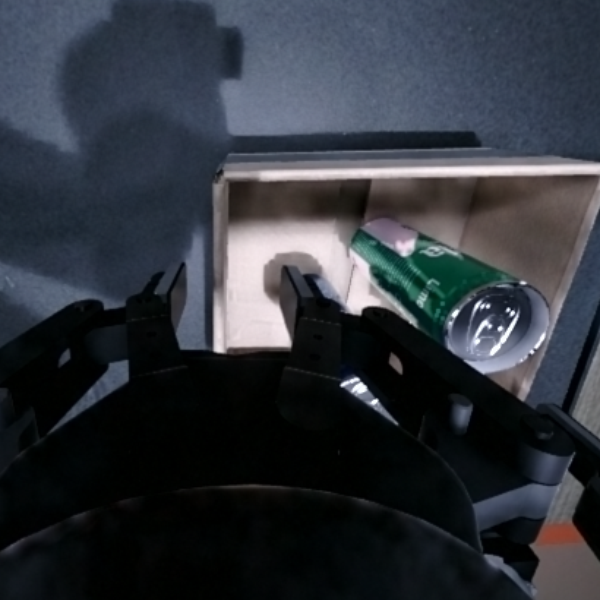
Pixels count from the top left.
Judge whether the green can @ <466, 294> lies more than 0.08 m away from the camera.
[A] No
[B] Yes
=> B
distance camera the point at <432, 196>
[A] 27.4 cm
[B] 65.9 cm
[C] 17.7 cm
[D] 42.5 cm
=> A
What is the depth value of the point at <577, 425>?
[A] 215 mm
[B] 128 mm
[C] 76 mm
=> A
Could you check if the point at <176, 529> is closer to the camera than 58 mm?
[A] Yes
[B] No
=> A
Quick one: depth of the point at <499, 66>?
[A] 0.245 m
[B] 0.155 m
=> A
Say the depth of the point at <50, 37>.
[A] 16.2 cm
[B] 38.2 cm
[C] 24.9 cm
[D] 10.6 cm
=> A
